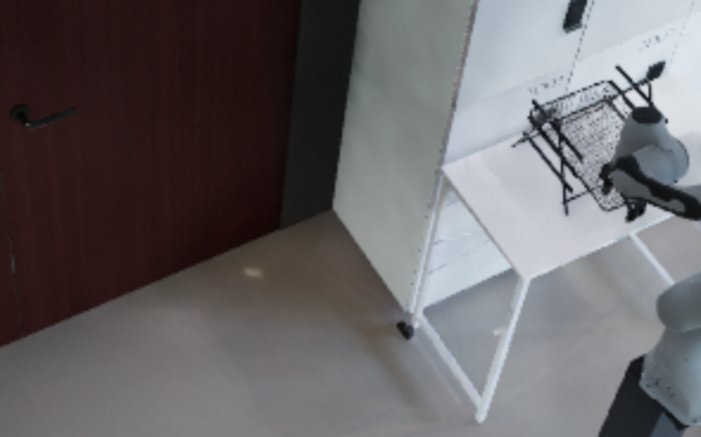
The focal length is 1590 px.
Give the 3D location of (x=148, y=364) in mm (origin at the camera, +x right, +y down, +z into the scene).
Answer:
(-589, 426, 4641)

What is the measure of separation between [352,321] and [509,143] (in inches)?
33.23

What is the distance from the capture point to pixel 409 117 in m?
4.285

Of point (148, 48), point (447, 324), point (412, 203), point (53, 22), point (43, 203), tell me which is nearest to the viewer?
point (53, 22)

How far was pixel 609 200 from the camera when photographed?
4.184 meters

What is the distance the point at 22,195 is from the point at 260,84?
27.91 inches

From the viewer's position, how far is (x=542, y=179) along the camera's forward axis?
4207mm

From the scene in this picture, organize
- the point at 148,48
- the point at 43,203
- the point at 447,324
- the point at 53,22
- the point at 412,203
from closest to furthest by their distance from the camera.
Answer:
the point at 53,22 < the point at 148,48 < the point at 43,203 < the point at 412,203 < the point at 447,324

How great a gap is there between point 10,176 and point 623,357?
75.74 inches

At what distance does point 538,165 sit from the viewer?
423.4 cm

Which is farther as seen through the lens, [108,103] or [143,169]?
[143,169]

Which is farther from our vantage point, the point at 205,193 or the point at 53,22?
the point at 205,193

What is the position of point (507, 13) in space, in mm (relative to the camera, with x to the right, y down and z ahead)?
(378, -495, 3818)

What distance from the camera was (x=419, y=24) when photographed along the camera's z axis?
4029 millimetres

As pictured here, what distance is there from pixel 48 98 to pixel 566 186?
1.332 m

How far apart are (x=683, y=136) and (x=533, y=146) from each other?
0.462m

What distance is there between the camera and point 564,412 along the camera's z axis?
15.334 ft

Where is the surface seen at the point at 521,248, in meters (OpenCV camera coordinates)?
(0.437, 0.076, 4.067)

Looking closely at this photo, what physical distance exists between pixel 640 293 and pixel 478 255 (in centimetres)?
56.8

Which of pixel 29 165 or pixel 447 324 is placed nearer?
pixel 29 165

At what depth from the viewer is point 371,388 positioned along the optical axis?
466.2 centimetres

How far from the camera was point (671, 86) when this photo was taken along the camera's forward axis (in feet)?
14.582

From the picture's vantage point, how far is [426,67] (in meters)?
4.085
